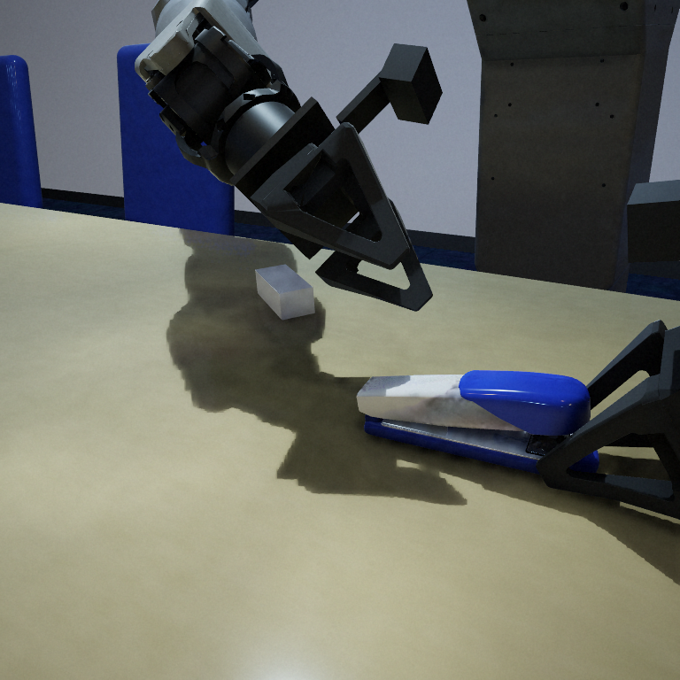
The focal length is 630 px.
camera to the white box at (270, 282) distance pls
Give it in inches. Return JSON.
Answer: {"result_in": 21.8}
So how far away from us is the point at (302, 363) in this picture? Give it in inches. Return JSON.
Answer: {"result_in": 18.2}
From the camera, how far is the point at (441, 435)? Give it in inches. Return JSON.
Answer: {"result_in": 13.6}
